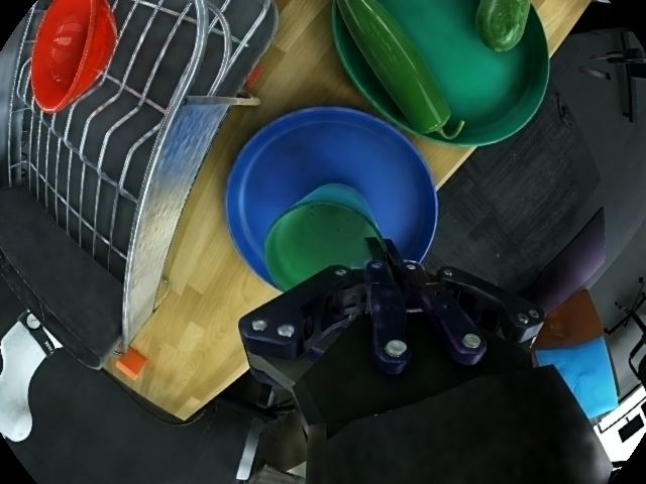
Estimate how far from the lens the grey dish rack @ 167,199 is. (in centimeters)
~14.3 centimeters.
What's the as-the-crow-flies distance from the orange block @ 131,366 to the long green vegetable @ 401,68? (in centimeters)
~64.7 centimeters.
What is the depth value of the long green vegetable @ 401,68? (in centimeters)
~13.5 centimeters.
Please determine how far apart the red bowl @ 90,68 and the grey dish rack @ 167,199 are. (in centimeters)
~12.1 centimeters.
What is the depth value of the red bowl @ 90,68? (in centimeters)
~9.6 centimeters.
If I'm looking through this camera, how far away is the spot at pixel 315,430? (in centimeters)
~5.1 centimeters.
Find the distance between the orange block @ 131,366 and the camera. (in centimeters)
~39.7 centimeters.
